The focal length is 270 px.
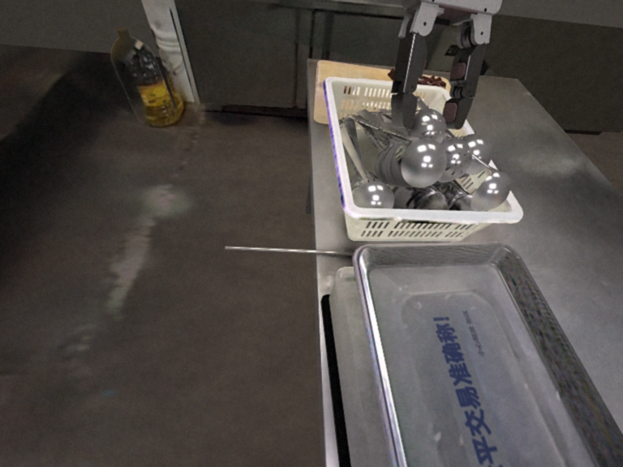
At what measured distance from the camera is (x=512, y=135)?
0.81 metres

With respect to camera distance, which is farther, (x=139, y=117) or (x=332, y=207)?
(x=139, y=117)

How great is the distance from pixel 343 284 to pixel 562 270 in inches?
19.45

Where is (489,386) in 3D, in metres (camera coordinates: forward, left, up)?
(0.298, -0.195, -0.167)

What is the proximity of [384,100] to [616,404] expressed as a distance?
71.9 cm

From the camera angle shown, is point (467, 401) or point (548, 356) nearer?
point (467, 401)

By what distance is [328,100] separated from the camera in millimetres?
595

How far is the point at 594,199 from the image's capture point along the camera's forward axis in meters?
0.68

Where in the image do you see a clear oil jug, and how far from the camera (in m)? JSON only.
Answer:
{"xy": [143, 80], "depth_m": 1.592}

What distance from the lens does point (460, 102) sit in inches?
18.26

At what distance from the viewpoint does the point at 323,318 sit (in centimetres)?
44.1

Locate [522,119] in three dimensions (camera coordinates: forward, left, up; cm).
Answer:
(86.5, -67.0, 36.1)

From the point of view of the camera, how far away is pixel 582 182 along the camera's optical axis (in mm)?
717

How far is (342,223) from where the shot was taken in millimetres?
564

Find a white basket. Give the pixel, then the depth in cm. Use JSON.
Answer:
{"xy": [352, 212], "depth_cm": 42.4}

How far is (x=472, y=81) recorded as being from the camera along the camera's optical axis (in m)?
0.45

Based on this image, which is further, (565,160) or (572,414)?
(565,160)

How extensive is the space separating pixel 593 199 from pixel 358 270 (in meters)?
0.75

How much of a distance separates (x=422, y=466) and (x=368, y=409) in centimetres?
6.5
